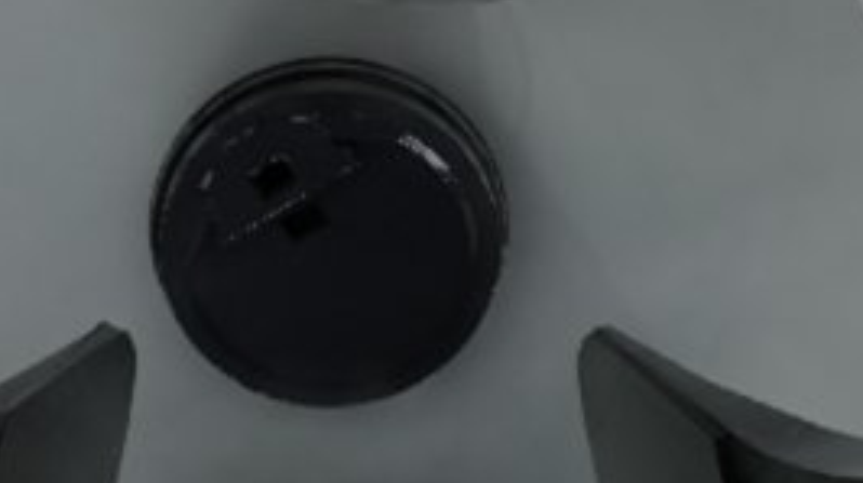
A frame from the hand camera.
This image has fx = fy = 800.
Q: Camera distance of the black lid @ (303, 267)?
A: Somewhere near 7.3 in.
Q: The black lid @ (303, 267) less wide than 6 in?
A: Yep.
